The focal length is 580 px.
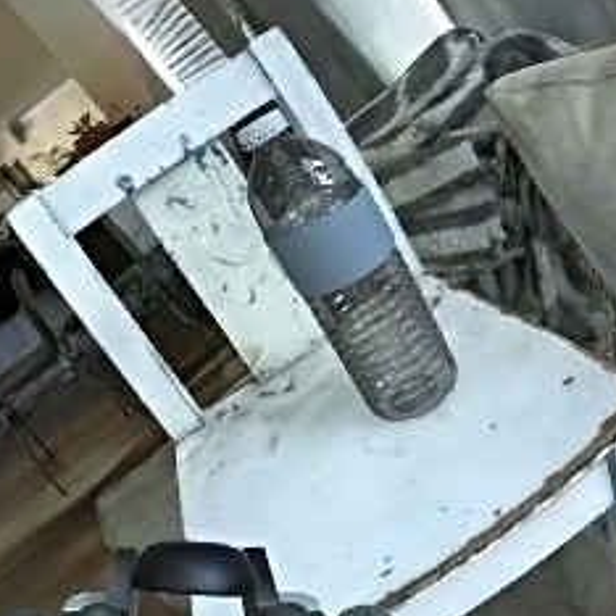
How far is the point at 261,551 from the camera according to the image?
0.574ft

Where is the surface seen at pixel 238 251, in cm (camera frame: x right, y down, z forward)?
(-5.6, -4.6, 46.2)

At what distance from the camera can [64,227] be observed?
414 millimetres

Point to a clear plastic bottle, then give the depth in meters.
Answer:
[396, 354], 0.322 meters

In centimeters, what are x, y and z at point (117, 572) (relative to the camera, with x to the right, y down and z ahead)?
(-5.5, 7.9, 15.2)

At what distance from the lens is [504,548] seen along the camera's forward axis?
0.864 feet

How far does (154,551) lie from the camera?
145mm

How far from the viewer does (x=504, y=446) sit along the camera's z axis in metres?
0.28

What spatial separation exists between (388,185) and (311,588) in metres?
0.45

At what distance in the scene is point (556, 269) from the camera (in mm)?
532

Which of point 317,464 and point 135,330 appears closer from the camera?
point 317,464

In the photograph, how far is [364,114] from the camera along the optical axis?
697 millimetres

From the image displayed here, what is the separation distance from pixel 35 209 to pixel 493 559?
0.39 meters

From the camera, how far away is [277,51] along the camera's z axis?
42.1 centimetres

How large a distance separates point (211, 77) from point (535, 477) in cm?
35.4

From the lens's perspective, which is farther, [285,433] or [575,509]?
[285,433]

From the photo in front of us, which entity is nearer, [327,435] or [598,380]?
[598,380]

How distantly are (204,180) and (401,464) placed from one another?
0.863ft
